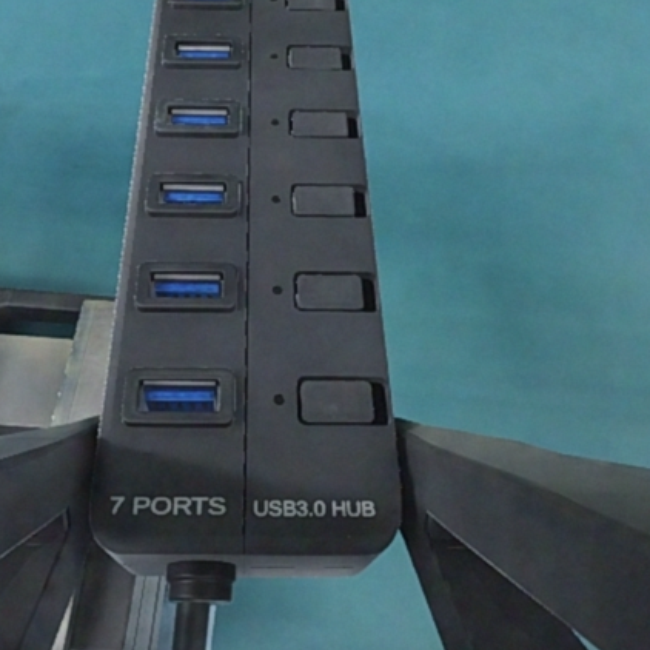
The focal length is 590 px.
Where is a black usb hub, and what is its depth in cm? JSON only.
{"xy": [204, 424], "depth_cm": 9.0}
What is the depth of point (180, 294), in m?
0.104
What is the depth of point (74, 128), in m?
0.294
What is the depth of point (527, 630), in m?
0.074
